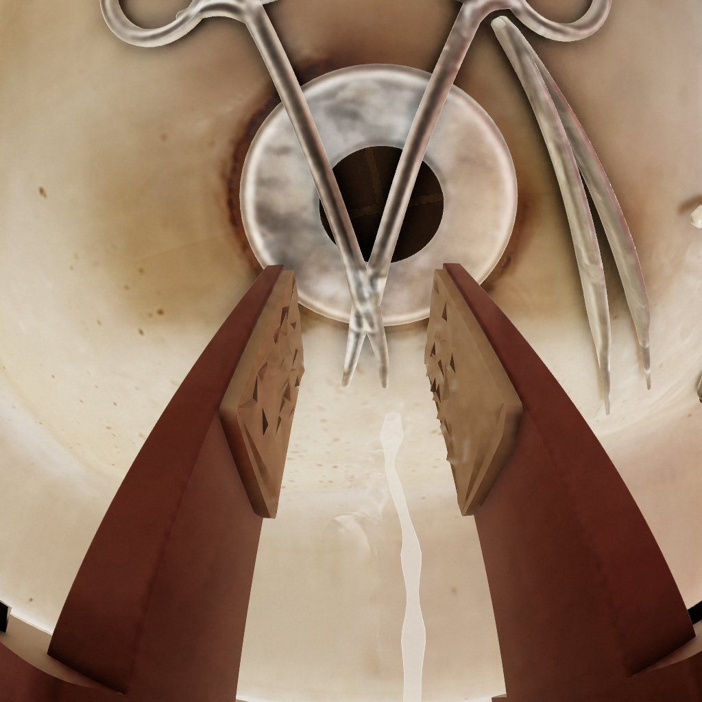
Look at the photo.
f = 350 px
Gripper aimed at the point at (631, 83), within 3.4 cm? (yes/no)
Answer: no
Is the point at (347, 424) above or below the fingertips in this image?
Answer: below
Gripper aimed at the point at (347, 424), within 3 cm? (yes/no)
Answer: no
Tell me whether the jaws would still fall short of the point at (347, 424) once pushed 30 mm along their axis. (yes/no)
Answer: no
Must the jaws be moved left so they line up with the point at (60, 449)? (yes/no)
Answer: yes
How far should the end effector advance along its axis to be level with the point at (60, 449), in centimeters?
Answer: approx. 1.4 cm
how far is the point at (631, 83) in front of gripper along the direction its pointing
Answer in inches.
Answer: approx. 0.2 in
